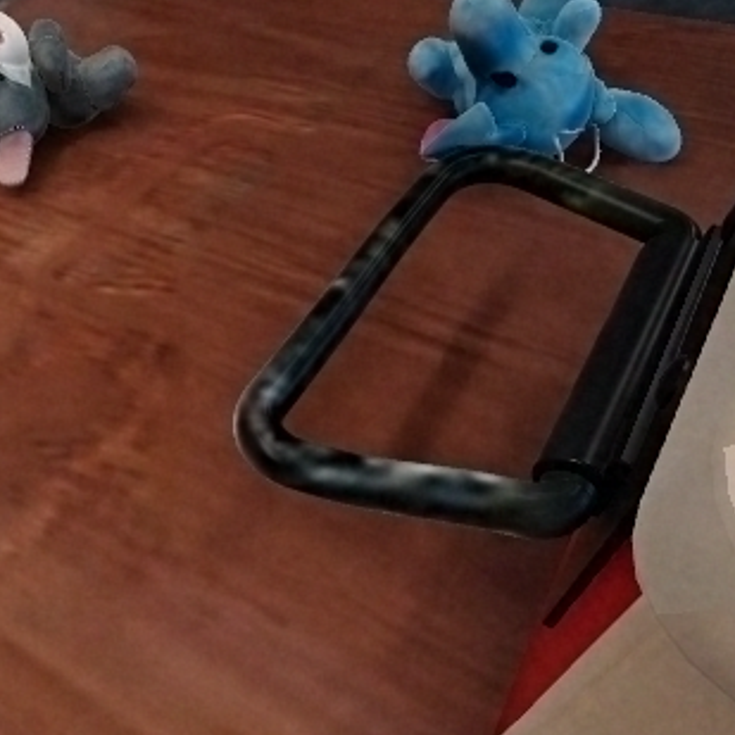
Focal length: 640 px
Operator: Which has the larger distance to the camera, the point at (298, 367) or the blue elephant plush toy at pixel (536, 58)? Format: JSON
Robot: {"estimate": "blue elephant plush toy at pixel (536, 58)"}
Operator: Report the depth value at the point at (543, 436). Use cm. Format: JSON
Robot: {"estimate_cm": 15.8}
Operator: Could you estimate how far the point at (683, 155) is from the camera? Use cm. Format: JSON
Robot: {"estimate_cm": 23.8}
